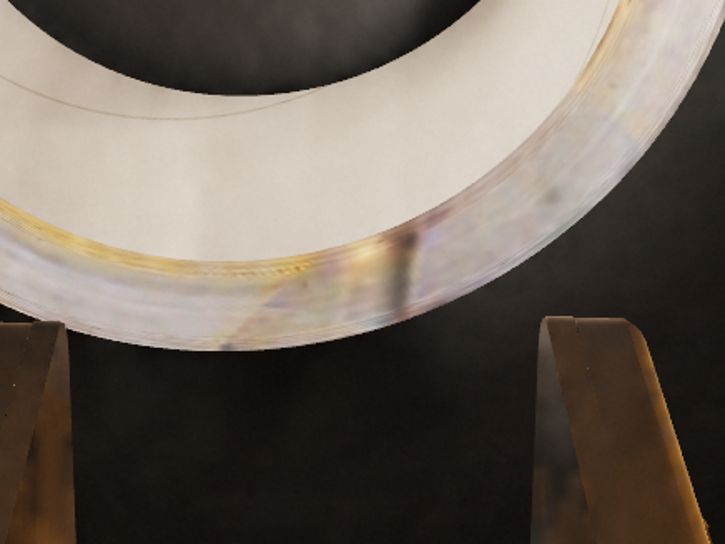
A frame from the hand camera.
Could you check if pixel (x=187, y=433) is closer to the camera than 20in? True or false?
true
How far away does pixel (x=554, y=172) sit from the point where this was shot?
That's 201mm.
